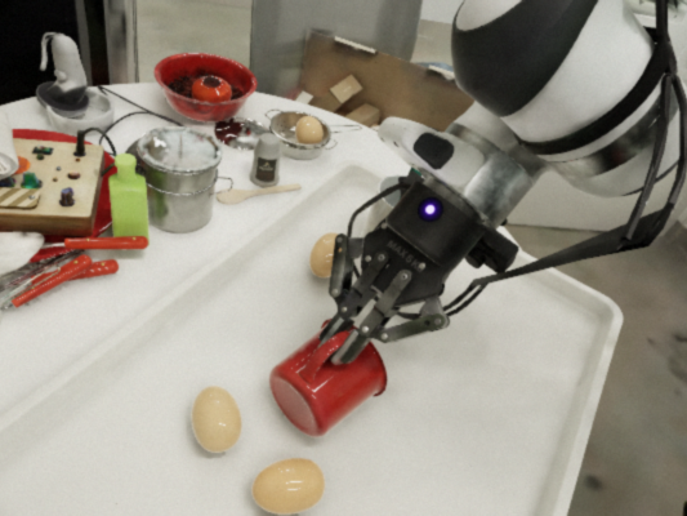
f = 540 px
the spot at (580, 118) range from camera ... 33 cm
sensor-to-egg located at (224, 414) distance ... 48 cm
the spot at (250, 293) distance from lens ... 64 cm
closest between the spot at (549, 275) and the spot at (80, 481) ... the spot at (80, 481)
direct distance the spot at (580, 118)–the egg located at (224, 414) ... 37 cm
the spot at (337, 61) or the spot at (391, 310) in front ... the spot at (391, 310)
